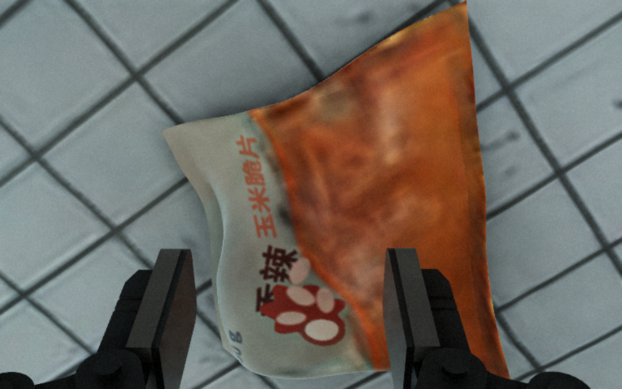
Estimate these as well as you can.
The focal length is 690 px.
To center on the point at x=602, y=56, the arm must translate right.
The vertical component of the point at x=602, y=56's offset from the gripper axis, in the wrist image, is 0.03 meters up.
Counting only the direction the gripper points, the point at x=602, y=56 is ahead of the jaw tips by 0.08 meters.
In the left-right direction, the point at x=364, y=121 is displaced from the claw by 0.02 meters right.
